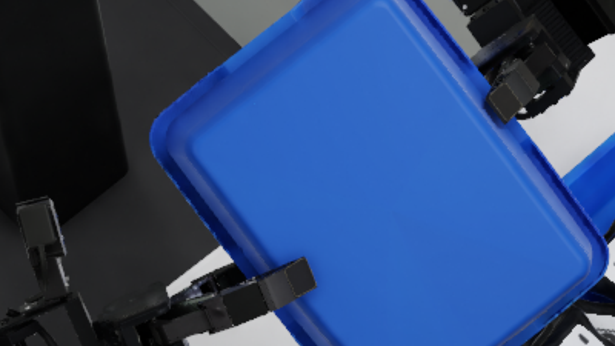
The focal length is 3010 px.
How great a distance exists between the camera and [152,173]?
3.550 m

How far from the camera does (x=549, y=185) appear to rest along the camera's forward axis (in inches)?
93.43

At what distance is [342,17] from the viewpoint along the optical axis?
2.277m

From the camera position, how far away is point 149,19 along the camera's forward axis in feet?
11.954

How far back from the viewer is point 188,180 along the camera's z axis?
7.697ft

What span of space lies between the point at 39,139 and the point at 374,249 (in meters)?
1.092

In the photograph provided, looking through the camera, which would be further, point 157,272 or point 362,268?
point 157,272

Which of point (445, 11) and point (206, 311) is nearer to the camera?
point (206, 311)

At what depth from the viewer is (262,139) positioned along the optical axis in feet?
7.452

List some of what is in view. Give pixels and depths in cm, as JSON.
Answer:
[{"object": "empty blue bin", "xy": [340, 88], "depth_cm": 227.3}]

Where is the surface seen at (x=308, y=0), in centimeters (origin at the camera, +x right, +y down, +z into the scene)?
(0.1, -13.4, 234.0)

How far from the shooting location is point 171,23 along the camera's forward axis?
364.0cm

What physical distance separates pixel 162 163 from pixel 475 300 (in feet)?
0.870

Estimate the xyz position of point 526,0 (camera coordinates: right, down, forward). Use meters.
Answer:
(0.186, -0.146, 2.548)

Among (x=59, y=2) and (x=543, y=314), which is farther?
(x=59, y=2)

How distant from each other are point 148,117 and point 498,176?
4.383ft

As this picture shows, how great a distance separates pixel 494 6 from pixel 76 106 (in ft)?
3.077

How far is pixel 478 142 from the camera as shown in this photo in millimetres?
2288
